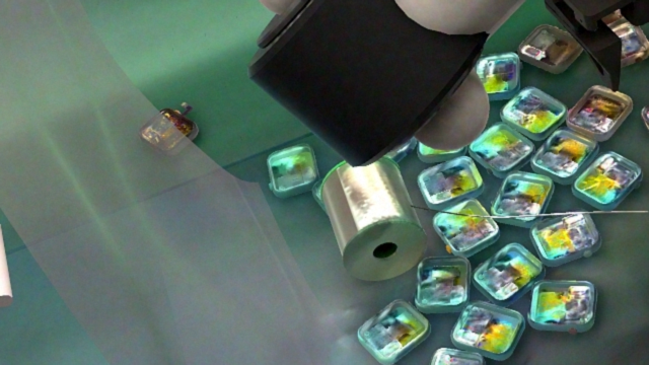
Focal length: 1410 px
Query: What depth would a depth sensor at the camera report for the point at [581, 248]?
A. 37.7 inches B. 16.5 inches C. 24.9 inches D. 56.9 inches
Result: A
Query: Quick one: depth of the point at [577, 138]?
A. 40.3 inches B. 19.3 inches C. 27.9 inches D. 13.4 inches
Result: A
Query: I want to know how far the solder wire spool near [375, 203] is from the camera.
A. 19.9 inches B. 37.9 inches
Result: B
